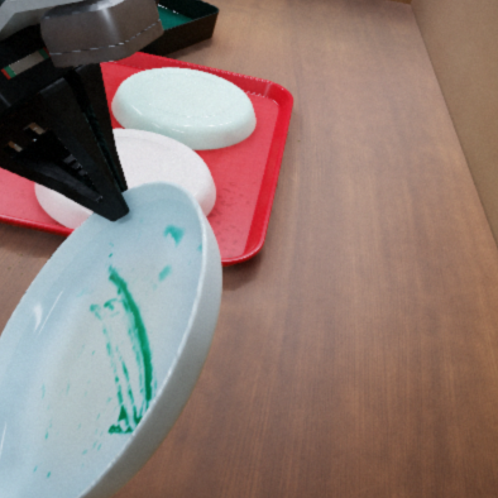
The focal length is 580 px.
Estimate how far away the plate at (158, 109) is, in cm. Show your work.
Actual size ≈ 17.5 cm
Edges: (120, 85), (254, 128)
Size in the image = sqrt((254 - 120)^2 + (128 - 85)^2) = 141 px
Depth = focal length * actual size / size in the image = 580 * 17.5 / 141 = 72.0 cm
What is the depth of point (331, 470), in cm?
41.6
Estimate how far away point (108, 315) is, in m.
0.32
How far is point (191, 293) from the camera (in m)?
0.27
